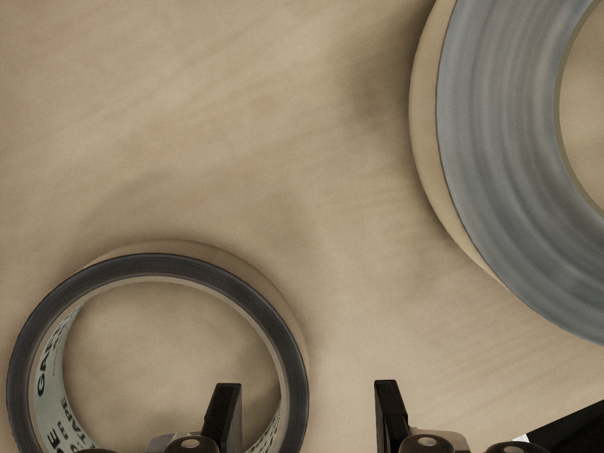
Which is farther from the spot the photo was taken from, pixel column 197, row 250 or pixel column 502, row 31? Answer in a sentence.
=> Of pixel column 197, row 250 and pixel column 502, row 31, the one sitting further away is pixel column 197, row 250.
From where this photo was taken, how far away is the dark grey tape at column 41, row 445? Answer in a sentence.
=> The dark grey tape at column 41, row 445 appears at a camera distance of 0.212 m.
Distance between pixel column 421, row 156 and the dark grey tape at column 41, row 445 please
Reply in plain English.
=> Straight-line distance, pixel column 421, row 156 to the dark grey tape at column 41, row 445: 0.146 m.
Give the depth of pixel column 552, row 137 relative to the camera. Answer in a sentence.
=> The distance between the lens and pixel column 552, row 137 is 0.176 m.
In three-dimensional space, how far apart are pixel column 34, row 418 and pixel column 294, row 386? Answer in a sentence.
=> From pixel column 34, row 418 to pixel column 294, row 386 it is 0.080 m.
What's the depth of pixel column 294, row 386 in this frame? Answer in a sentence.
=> The camera is separated from pixel column 294, row 386 by 0.209 m.
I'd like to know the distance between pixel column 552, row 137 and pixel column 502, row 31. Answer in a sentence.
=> In the real scene, pixel column 552, row 137 and pixel column 502, row 31 are separated by 0.030 m, point to point.
